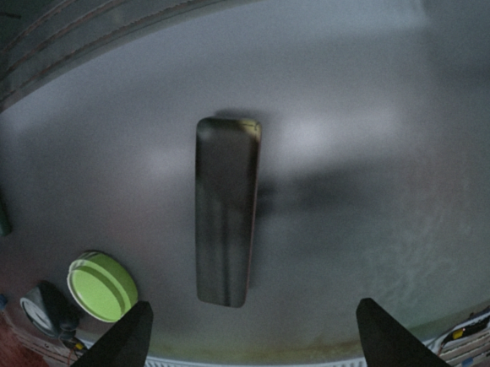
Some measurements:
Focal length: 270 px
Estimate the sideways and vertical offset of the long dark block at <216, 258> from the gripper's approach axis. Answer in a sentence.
To line the gripper up with the long dark block at <216, 258> in its own frame, it should move 2.6 centimetres to the left and 4.4 centimetres down.

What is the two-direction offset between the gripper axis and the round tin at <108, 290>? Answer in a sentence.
The sideways and vertical offset from the gripper's axis to the round tin at <108, 290> is 13.8 centimetres to the left and 10.4 centimetres down.

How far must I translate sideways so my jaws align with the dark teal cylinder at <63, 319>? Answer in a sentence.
The left/right displacement of the dark teal cylinder at <63, 319> relative to the tool tip is 24.4 centimetres to the left.

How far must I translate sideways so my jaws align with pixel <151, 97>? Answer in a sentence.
The left/right displacement of pixel <151, 97> relative to the tool tip is 7.8 centimetres to the left.

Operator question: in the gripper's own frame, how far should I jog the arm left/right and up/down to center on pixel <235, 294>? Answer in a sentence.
To line the gripper up with pixel <235, 294> in its own frame, it should move 1.3 centimetres to the left and 7.8 centimetres down.

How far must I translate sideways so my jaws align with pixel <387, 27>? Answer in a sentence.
The left/right displacement of pixel <387, 27> relative to the tool tip is 9.9 centimetres to the right.

